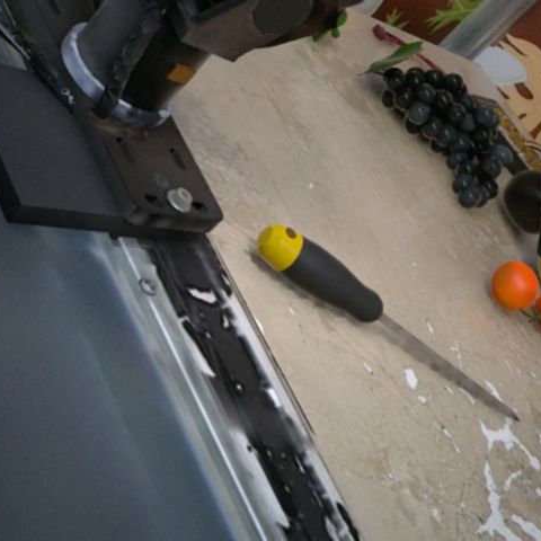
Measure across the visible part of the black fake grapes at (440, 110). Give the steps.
True size ≈ 15.1 cm
Endpoints: (394, 52), (495, 179)
Size in the image = √((495 − 394)² + (179 − 52)²) = 162 px
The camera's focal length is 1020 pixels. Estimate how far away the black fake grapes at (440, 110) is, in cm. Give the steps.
Depth = focal length × true size ÷ size in the image = 1020 × 15.1 ÷ 162 = 95.1 cm
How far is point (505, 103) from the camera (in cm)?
125.1
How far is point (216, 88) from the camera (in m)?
0.731
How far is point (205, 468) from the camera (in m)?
0.467
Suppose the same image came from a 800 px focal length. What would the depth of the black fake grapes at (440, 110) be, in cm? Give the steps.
Depth = focal length × true size ÷ size in the image = 800 × 15.1 ÷ 162 = 74.6 cm
